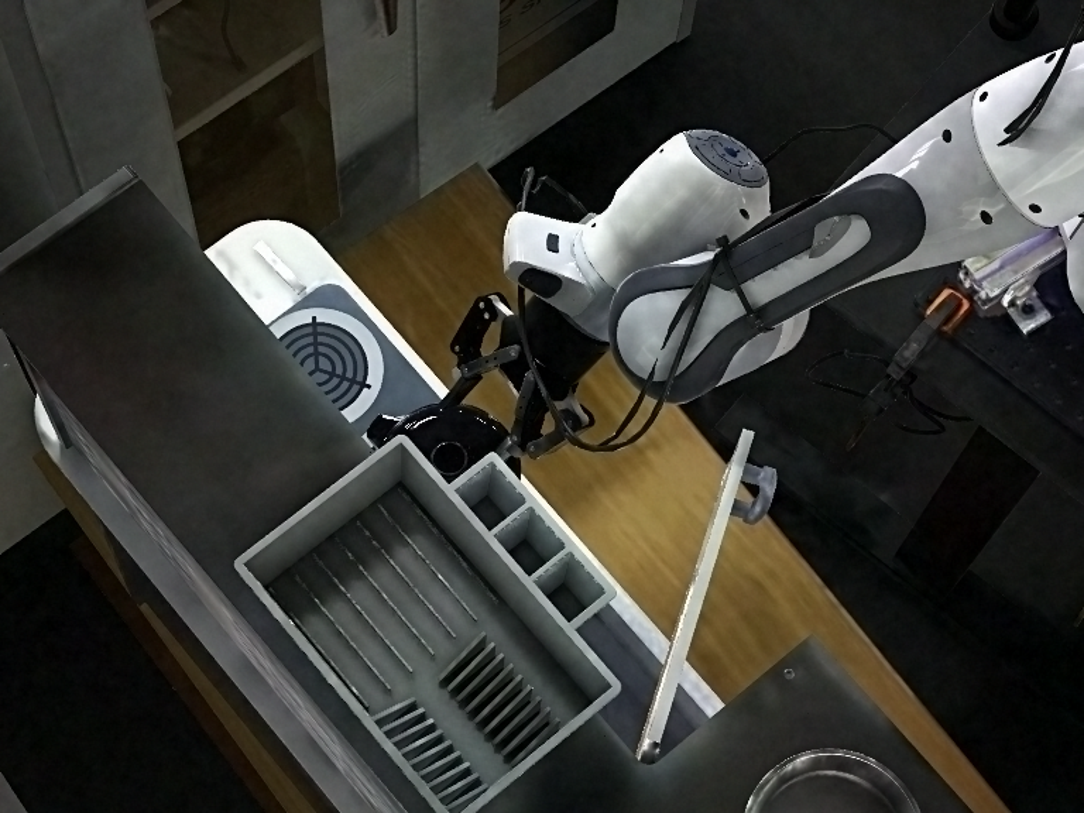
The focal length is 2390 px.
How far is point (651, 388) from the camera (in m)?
1.718
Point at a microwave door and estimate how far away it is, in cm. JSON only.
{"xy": [673, 657], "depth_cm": 167.8}
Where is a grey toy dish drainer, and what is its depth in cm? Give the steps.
Pixel: (445, 659)
Edge pixels: (341, 478), (559, 742)
Size in pixels = √((559 − 341)² + (742 − 478)²) = 342 px
True size ≈ 23.5 cm
Depth = focal length × true size ÷ size in pixels = 2390 × 23.5 ÷ 342 = 164.2 cm
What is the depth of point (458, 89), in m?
2.864
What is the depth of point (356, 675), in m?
1.650
